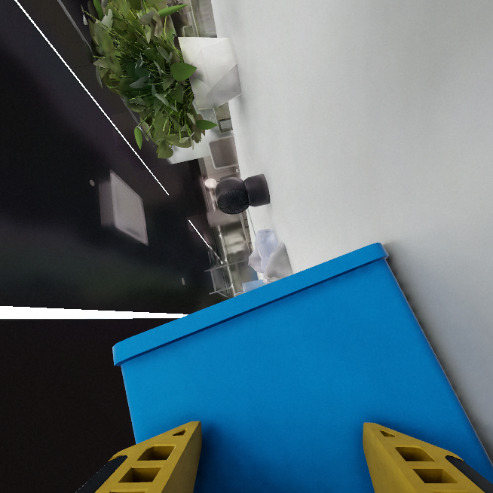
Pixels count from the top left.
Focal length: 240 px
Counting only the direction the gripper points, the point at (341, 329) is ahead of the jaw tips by 24 mm.
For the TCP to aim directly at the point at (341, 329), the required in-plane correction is 35 mm right and 41 mm up.
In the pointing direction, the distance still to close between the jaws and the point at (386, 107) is 27 mm.
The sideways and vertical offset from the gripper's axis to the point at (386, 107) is 57 mm right and 165 mm up.
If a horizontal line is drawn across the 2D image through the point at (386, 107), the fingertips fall below it.
